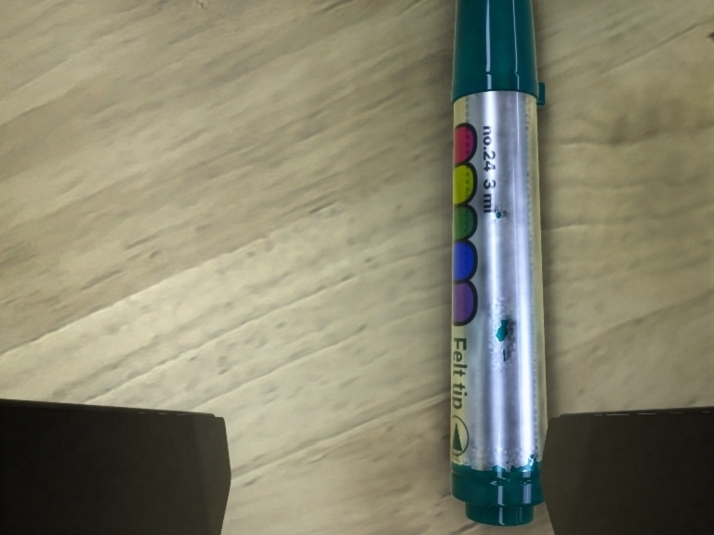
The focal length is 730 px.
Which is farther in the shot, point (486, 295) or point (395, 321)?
point (395, 321)

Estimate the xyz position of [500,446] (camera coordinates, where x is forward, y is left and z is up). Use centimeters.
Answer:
(13.9, -2.7, -3.4)

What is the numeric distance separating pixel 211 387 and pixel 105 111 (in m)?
0.07

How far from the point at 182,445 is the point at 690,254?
0.12 m

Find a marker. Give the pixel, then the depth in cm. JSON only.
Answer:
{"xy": [493, 123], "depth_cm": 14.5}

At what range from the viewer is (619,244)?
0.16 m

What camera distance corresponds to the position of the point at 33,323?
17.1 centimetres

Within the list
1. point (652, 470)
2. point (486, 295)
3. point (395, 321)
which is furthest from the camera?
point (395, 321)

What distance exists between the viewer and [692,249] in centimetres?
15.8

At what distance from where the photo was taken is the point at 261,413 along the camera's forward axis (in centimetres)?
16.4

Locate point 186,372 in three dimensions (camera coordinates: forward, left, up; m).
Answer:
(0.167, 0.039, -0.024)

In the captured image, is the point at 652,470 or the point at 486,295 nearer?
the point at 652,470

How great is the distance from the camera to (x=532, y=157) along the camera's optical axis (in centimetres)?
14.7

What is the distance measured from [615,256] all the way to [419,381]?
0.05 metres

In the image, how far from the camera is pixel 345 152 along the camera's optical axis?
0.17 meters

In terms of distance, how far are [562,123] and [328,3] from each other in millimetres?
60

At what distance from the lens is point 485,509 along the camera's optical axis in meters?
0.14

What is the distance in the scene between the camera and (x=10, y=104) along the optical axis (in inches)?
6.87
